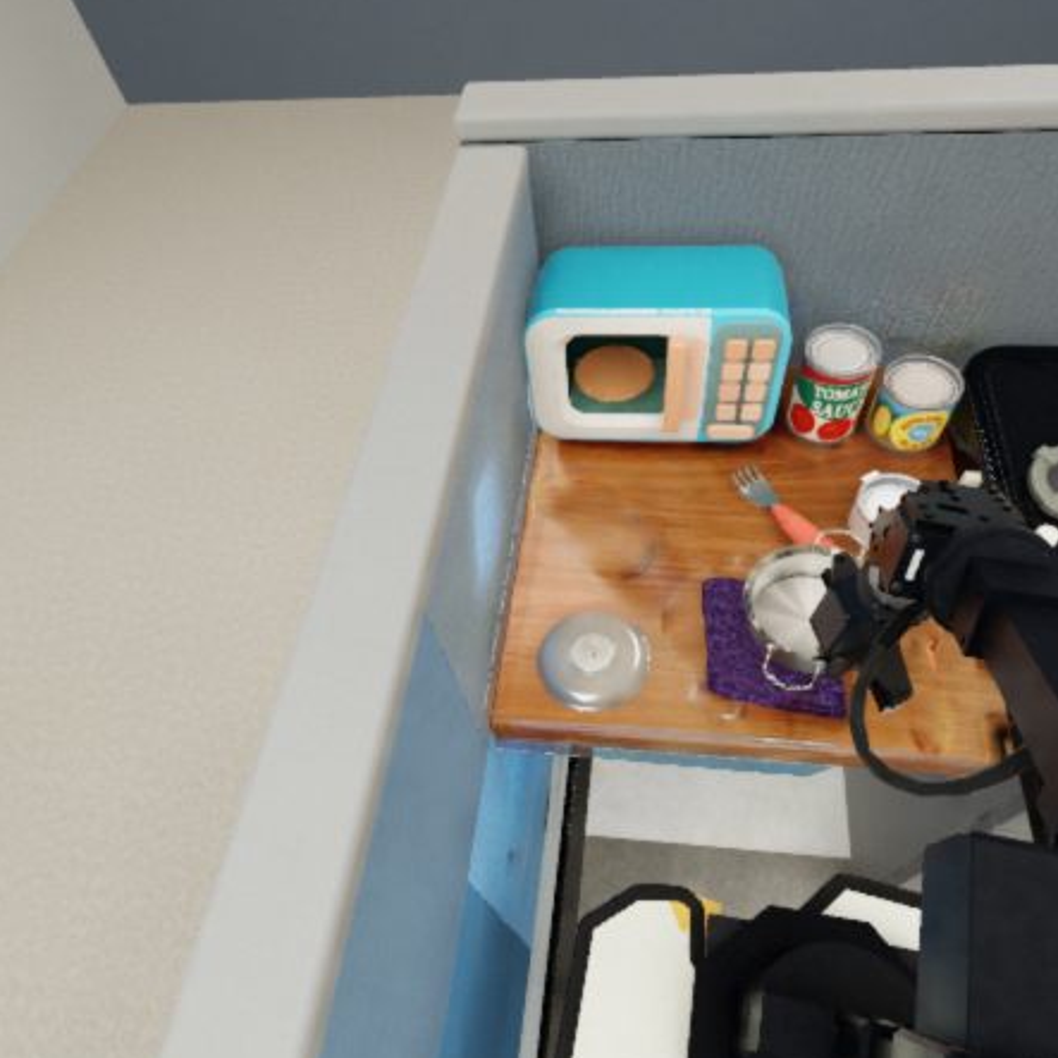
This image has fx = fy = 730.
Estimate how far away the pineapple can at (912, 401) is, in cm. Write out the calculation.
Actual span ≈ 8.8 cm
Edges: (889, 448), (934, 358)
Span in the image = √((934 − 889)² + (448 − 358)²) = 101 px
Depth = focal length × actual span / span in the image = 730 × 8.8 / 101 = 63.6 cm
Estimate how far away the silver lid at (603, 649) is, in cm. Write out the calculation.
Actual span ≈ 8.8 cm
Edges: (556, 697), (630, 623)
Span in the image = √((630 − 556)² + (697 − 623)²) = 105 px
Depth = focal length × actual span / span in the image = 730 × 8.8 / 105 = 61.2 cm
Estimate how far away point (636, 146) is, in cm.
58.7
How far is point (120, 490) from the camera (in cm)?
175.1
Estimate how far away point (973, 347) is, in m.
0.712
